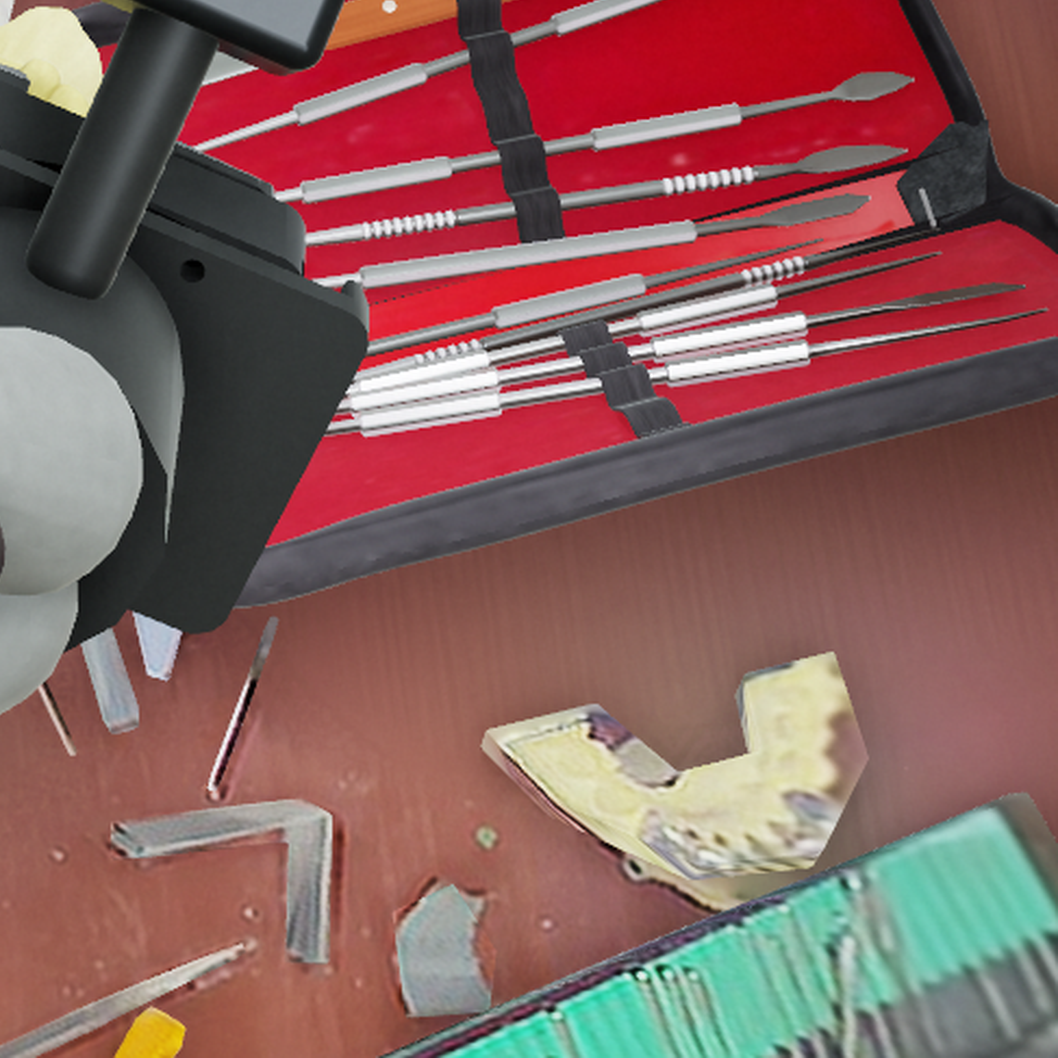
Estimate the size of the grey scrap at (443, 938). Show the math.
Physical span ≈ 2.5 cm
Edges: (438, 891), (453, 1014)
Apparent span = √((453 - 438)² + (1014 - 891)²) = 124 px
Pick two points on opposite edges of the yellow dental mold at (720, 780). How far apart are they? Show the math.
Physical span ≈ 6.4 cm
Edges: (551, 818), (866, 749)
Apparent span = √((866 - 551)² + (818 - 749)²) = 322 px
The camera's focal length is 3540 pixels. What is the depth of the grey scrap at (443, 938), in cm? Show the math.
Distance from the camera = focal length × physical span / apparent span = 3540 × 2.5 / 124 = 71.4 cm
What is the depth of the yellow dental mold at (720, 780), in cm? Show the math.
Distance from the camera = focal length × physical span / apparent span = 3540 × 6.4 / 322 = 70.4 cm
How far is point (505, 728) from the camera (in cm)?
70.9
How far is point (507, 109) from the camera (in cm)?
77.2
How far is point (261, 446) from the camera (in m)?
0.571
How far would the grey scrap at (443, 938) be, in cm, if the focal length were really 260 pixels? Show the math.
Distance from the camera = focal length × physical span / apparent span = 260 × 2.5 / 124 = 5.2 cm
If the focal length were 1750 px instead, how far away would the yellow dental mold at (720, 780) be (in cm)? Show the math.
Distance from the camera = focal length × physical span / apparent span = 1750 × 6.4 / 322 = 34.8 cm
